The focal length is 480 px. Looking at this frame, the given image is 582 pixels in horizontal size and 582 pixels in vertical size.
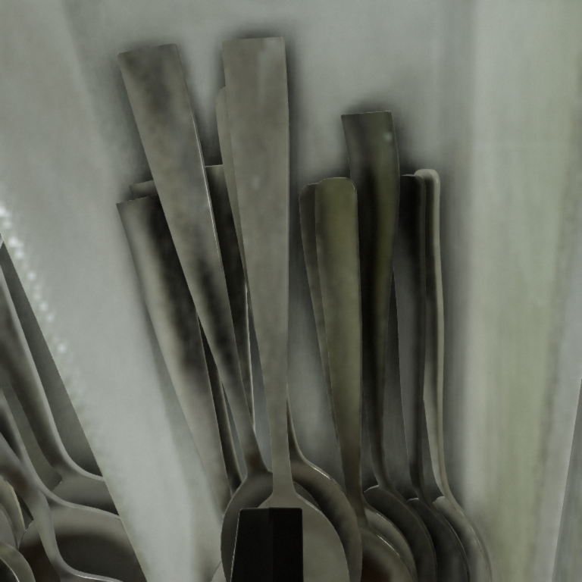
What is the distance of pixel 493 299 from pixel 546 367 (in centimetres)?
2.6

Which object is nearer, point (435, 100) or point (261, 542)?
point (261, 542)

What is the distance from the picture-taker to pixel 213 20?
0.408ft

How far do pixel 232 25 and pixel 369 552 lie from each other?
0.619 feet

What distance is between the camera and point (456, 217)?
145 millimetres

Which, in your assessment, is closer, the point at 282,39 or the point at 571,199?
the point at 571,199

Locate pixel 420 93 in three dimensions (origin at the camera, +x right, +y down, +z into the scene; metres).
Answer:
(0.036, -0.054, 0.131)

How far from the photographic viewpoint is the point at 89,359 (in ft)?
0.395

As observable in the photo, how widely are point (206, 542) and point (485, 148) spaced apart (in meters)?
0.170

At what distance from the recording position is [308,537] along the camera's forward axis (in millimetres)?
164

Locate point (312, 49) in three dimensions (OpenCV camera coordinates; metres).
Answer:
(0.006, -0.064, 0.127)

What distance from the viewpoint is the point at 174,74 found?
0.420 ft

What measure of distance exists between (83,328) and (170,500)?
2.89 inches

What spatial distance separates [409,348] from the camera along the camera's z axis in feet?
0.504

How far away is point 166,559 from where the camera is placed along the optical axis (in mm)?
153

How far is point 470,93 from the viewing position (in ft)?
0.415

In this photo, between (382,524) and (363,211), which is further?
(382,524)
